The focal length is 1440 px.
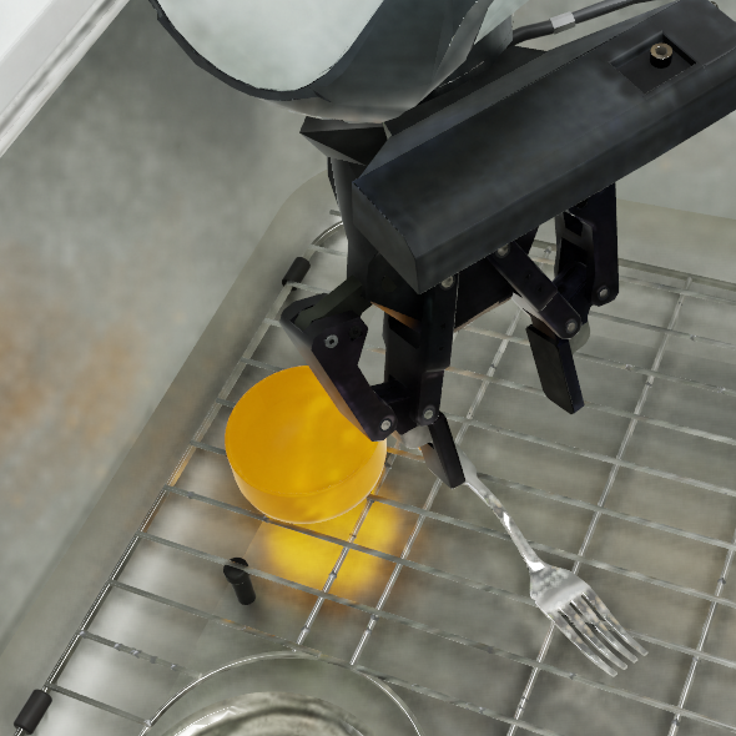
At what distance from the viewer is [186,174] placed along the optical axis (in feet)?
2.222

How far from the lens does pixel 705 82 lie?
17.57 inches

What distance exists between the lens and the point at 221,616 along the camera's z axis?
668 mm

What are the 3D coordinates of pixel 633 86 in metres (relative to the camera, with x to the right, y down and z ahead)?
(0.082, -0.087, 0.443)

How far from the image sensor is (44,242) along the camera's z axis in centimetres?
59.1

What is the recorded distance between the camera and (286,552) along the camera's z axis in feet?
2.247

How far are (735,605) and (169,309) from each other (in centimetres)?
29.2

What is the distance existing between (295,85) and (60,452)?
0.336 metres

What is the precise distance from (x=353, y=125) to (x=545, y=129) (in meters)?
0.085

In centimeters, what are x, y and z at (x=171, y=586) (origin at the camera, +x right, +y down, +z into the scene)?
(-9.2, 10.2, 67.9)

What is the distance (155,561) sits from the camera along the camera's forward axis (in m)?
0.684

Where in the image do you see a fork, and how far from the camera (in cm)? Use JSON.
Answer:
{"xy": [561, 590], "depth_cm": 62.0}

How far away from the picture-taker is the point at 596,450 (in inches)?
27.29

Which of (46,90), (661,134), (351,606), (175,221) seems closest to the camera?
(661,134)

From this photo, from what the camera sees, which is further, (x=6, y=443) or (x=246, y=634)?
(x=246, y=634)

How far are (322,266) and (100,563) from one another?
207 mm

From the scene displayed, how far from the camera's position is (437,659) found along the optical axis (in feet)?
2.100

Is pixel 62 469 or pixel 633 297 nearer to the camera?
pixel 62 469
